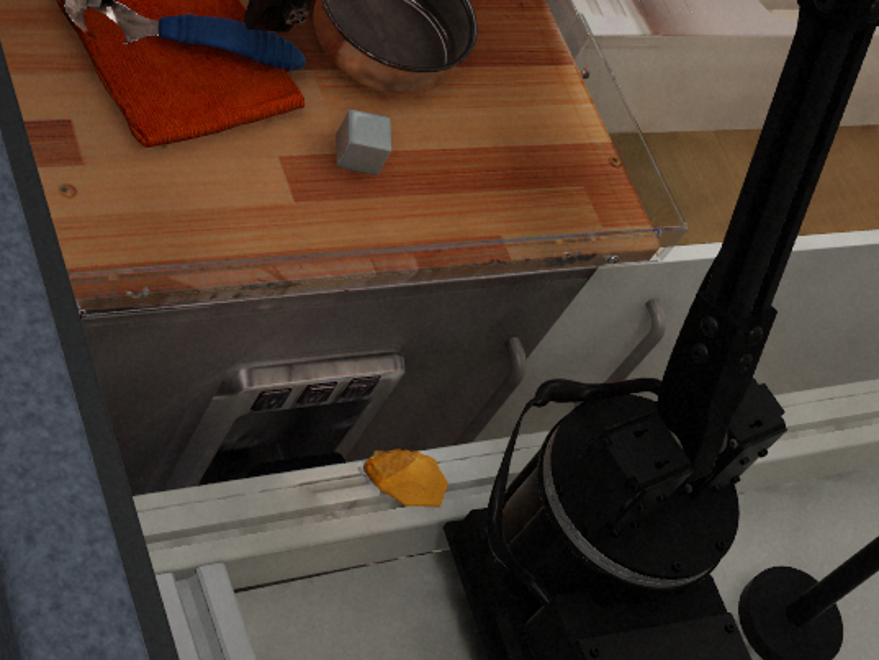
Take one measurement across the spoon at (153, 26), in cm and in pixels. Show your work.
True size ≈ 13.0 cm
Edges: (67, 12), (301, 52)
Size in pixels = √((301 − 67)² + (52 − 12)²) = 237 px
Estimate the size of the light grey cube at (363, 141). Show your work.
True size ≈ 3.3 cm
Edges: (357, 171), (369, 113)
Size in pixels = √((369 − 357)² + (171 − 113)²) = 59 px
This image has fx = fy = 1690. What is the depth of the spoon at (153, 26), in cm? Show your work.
Depth = focal length × true size / size in pixels = 1690 × 13.0 / 237 = 92.7 cm
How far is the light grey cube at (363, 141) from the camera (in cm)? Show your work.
Depth = focal length × true size / size in pixels = 1690 × 3.3 / 59 = 94.5 cm
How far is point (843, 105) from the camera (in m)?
0.623
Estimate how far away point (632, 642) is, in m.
0.744
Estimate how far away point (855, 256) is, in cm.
120.7
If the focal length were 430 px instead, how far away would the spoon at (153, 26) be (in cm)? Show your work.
Depth = focal length × true size / size in pixels = 430 × 13.0 / 237 = 23.6 cm
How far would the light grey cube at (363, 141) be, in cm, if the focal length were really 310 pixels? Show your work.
Depth = focal length × true size / size in pixels = 310 × 3.3 / 59 = 17.3 cm
